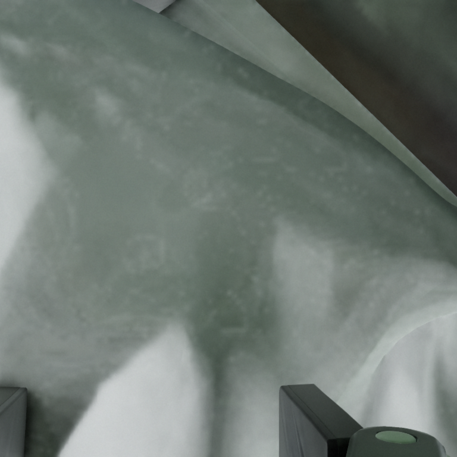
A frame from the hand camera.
[request] Tell me how to nudge the arm so it's aiming right at point <409, 154>.
1) 0.133 m to the right, then 0.086 m down 2) 0.133 m to the right, then 0.086 m up 3) 0.133 m to the left, then 0.086 m up 4) 0.133 m to the left, then 0.086 m down
[reply] 2
[request] For point <290, 71>, what's the left/right correction for the gripper?
1) 0.073 m to the left 2) 0.073 m to the right
[reply] 2
[request] how far forward along the gripper's axis is point <290, 71> relative to the finger tips
1) 0.229 m 2) 0.139 m
[reply] 1
[request] How much reach is still needed along the approach axis to get level with point <409, 154>?
1) 0.214 m 2) 0.122 m
[reply] 1
